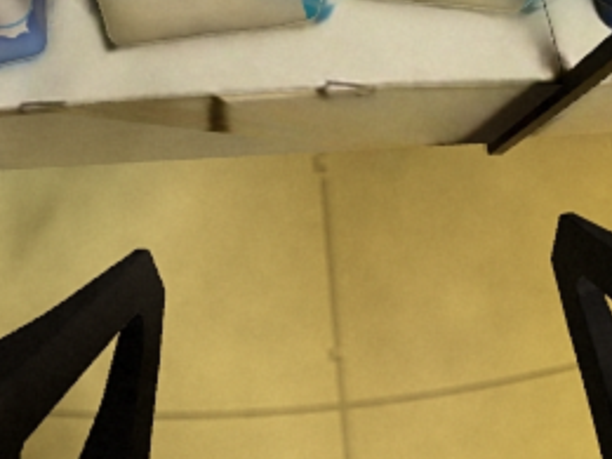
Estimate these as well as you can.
Query: How far is the point at (500, 184) from me, looking through this camera? Answer in centimeters. Digits only.
Result: 90.3
Query: Camera distance of the point at (213, 182)? Answer in centimeters. Digits only.
Result: 86.9
Query: What's the length of the vector from the point at (394, 316) to the point at (213, 182)? Answer in centimeters. Digits only.
Result: 36.8
Query: Which is the more faraway one, the point at (422, 83) or the point at (318, 196)?
Result: point at (318, 196)
Query: How far apart are the point at (500, 184) and the point at (384, 264) in real space, point to point? Answer in centimeters. Digits only.
Result: 25.6
